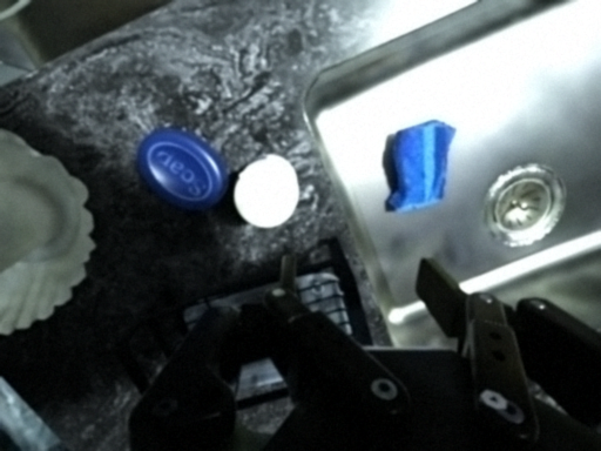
Prompt: find the forward offset of the sink strainer near (529,194) from the fingertips along the approach axis
Response: Still 31.0 centimetres.

Prompt: Align with point (153,126): left or right?
Response: Left, judging by the image.

Prompt: Estimate depth: the blue sponge near (411,159).
Response: Around 40.1 centimetres.

Prompt: The blue sponge near (411,159) relative to the end effector axis, up/down, as seen from the wrist camera?
Response: Nudge it 3.5 centimetres up.

Prompt: Tell me whether the jaws would still fall short of the black wire rack near (238,296) once pushed 9 centimetres along their axis.
Response: yes

Prompt: Need depth of point (153,126) from the camera.
Response: 26.5 centimetres, roughly.

Prompt: Relative to the TCP, is the black wire rack near (238,296) off to the right?
Response: no

Prompt: Quick one: lateral offset from the jaws to the blue sponge near (411,159)?
Response: Roughly 11.5 centimetres right.

